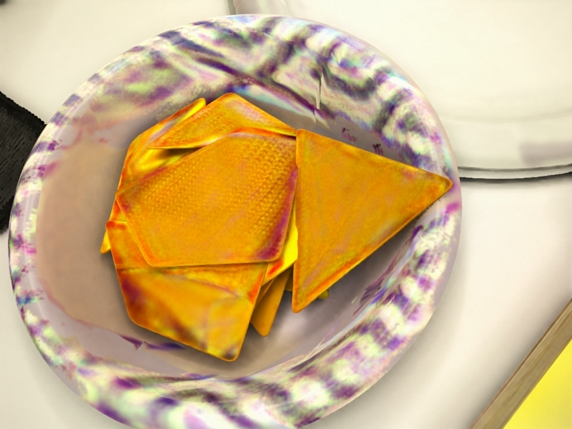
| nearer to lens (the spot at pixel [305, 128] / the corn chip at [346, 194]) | The corn chip at [346, 194] |
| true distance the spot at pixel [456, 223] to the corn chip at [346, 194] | 0.037 meters |
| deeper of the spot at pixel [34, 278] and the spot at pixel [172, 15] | The spot at pixel [172, 15] |
